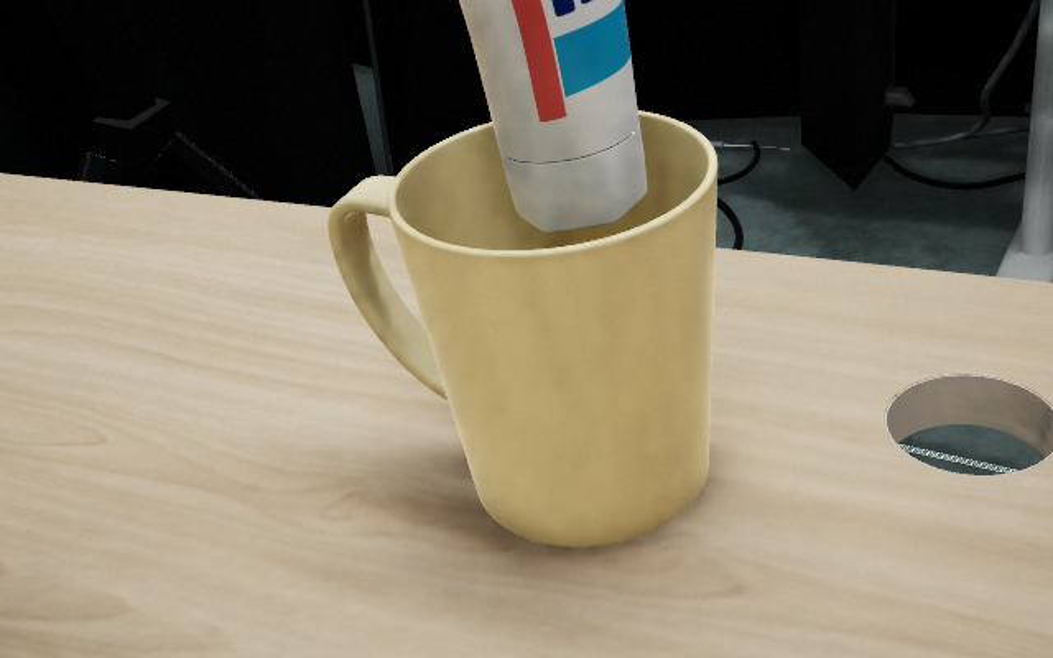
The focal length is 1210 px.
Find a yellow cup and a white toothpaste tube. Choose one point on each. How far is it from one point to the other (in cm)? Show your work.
Yellow cup: pixel (512, 333), depth ≈ 29.9 cm
White toothpaste tube: pixel (553, 109), depth ≈ 29.3 cm
Gap in the image plane ≈ 5.5 cm
Depth gap = 29.9 − 29.3 = 0.6 cm
Total distance = √(gap in the image plane² + depth gap²) = √(5.5² + 0.6²) = 5.5 cm
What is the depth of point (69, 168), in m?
1.672
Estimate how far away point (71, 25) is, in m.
1.426
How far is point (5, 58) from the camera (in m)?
1.561
